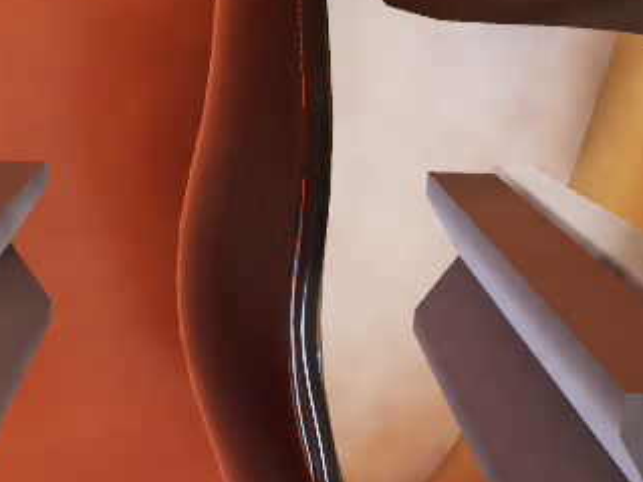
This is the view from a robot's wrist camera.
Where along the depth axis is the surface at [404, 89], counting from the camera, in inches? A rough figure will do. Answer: 7 inches
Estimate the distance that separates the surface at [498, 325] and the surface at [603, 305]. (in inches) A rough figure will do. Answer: 1 inch
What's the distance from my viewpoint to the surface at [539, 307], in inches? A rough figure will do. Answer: 3 inches
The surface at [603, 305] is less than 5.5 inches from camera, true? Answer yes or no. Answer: yes
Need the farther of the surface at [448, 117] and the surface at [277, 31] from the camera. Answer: the surface at [448, 117]
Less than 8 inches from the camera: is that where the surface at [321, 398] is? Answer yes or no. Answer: yes
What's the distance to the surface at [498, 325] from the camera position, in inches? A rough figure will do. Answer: 4 inches
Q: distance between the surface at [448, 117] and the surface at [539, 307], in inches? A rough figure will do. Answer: 4 inches
